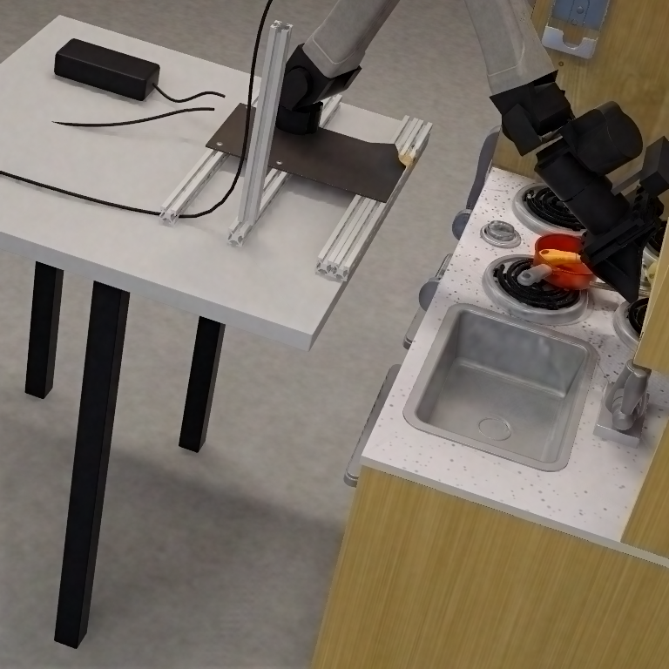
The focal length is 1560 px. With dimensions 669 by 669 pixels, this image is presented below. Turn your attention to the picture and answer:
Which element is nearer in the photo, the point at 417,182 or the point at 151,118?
the point at 151,118

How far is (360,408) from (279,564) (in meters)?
0.42

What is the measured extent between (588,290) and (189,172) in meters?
0.52

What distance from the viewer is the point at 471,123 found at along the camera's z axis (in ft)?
11.78

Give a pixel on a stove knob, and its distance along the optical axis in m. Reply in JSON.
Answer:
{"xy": [502, 234], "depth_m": 2.012}

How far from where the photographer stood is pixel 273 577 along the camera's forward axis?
7.588 feet

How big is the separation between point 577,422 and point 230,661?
2.283ft

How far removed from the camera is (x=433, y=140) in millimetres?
3491

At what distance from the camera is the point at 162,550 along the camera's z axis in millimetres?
2316

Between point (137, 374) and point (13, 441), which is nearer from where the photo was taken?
point (13, 441)

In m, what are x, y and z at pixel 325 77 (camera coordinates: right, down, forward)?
(-0.011, -0.319, 1.935)

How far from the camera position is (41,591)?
86.89 inches

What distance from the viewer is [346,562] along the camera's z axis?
1.71m

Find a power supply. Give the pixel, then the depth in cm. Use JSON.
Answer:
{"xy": [118, 78], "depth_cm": 204.6}

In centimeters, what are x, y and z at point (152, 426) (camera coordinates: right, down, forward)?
(-29.6, 14.9, 253.6)

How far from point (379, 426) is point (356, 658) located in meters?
0.30

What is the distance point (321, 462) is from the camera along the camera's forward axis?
2541mm

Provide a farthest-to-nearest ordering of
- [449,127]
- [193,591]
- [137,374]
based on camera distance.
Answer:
[449,127] > [137,374] > [193,591]

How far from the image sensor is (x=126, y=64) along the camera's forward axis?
6.769 ft

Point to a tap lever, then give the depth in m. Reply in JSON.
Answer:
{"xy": [637, 381], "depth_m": 1.657}
